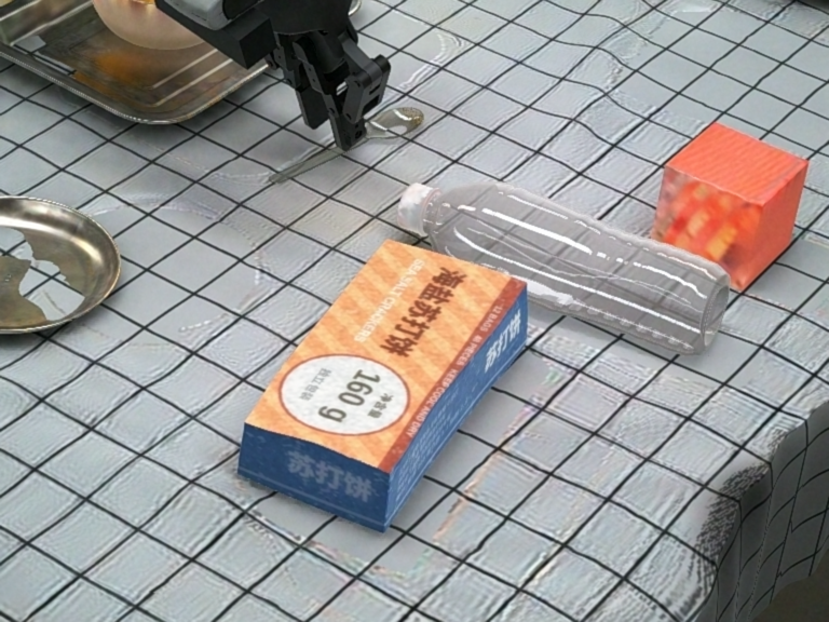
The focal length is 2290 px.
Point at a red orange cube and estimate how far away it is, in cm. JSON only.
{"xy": [726, 188], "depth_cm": 146.0}
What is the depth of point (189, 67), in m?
1.640
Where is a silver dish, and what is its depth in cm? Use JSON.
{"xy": [94, 251], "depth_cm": 144.8}
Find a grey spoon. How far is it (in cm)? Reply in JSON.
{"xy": [413, 118], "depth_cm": 160.9}
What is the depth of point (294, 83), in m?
1.532
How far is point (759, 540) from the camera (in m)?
1.365
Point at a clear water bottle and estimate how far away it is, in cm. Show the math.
Location: (503, 224)
Edges: (427, 206), (721, 321)
Size in pixels = √((721 − 427)² + (321 − 206)²) = 316 px
Actual size ≈ 19.9 cm
Depth = focal length × actual size / size in pixels = 2290 × 19.9 / 316 = 144.2 cm
